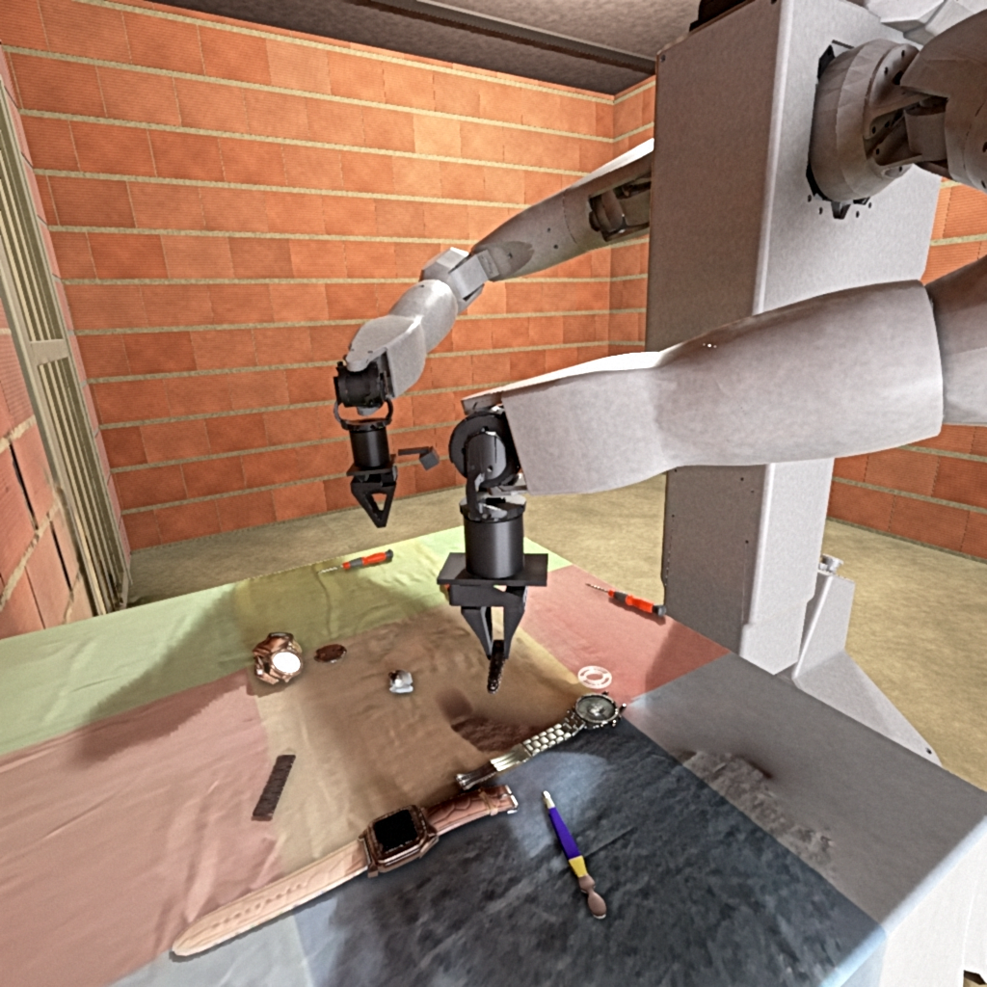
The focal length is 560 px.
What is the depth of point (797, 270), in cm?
66.8
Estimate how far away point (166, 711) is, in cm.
58.8
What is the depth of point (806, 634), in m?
1.011
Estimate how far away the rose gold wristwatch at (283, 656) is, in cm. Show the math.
Actual size ≈ 5.2 cm
Opposite edges: (254, 660), (301, 655)
Apparent size = sqrt((301 - 254)^2 + (660 - 655)^2) = 47 px
Depth = focal length * actual size / apparent size = 560 * 5.2 / 47 = 62.0 cm
